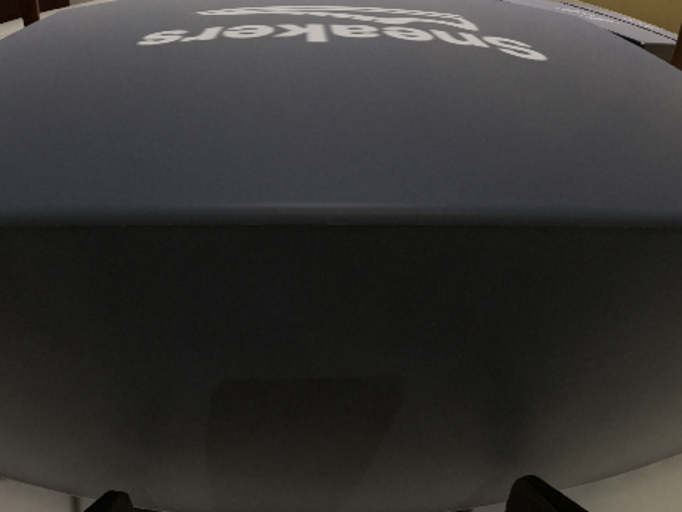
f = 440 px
Give me the direct distance from point (339, 351) to point (339, 34).
(A) 6.6 centimeters
(B) 4.7 centimeters
(C) 9.2 centimeters
(D) 3.3 centimeters
C
For this image, is point (339, 351) less than 3 centimeters away from the camera?
(A) No
(B) Yes
A
Guess how far point (339, 34) is from the lens.
(A) 11.4 centimeters
(B) 5.5 centimeters
A
Which one is more distant from the lens: point (238, 238) or point (269, 49)?
(A) point (269, 49)
(B) point (238, 238)
A
Is distance camera to point (95, 218) smaller than 9 centimeters?
(A) No
(B) Yes
B
Find the distance between point (429, 138) and the camera.
(A) 0.6 centimeters
(B) 1.4 centimeters
(C) 6.5 centimeters
(D) 3.0 centimeters
C
What's the camera depth reading for point (74, 324)?
(A) 3.9 centimeters
(B) 5.8 centimeters
(C) 1.7 centimeters
(D) 2.6 centimeters
B
